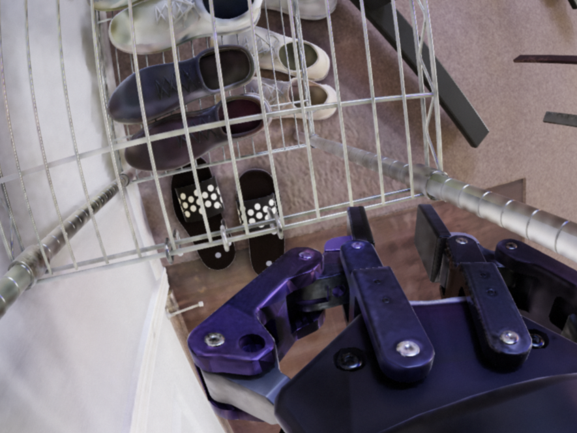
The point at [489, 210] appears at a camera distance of 8.9 in.
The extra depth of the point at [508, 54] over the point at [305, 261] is 30.9 in.
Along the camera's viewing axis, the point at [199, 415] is 32.4 in out.
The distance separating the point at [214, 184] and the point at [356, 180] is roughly 14.4 in.
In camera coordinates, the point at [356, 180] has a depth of 36.3 in.
